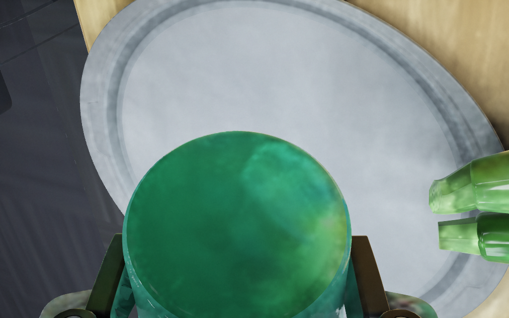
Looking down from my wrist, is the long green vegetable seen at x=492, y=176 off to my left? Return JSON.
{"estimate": false}
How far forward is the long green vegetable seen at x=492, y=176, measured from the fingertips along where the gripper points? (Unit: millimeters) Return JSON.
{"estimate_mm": 114}
